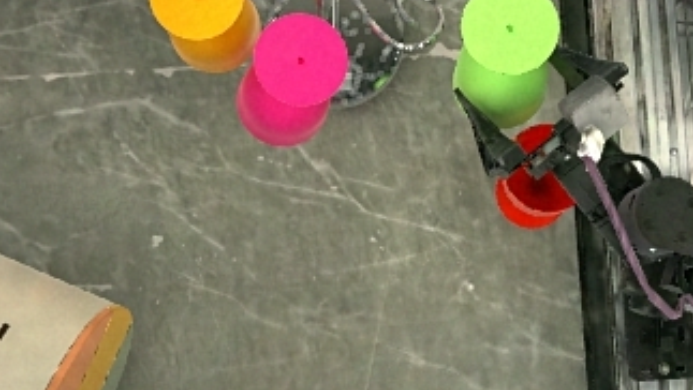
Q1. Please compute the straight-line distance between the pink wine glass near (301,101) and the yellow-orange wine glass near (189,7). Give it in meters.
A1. Straight line: 0.12 m.

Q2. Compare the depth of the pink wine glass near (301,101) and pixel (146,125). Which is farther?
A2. pixel (146,125)

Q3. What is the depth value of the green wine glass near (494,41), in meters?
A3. About 1.02 m from the camera.

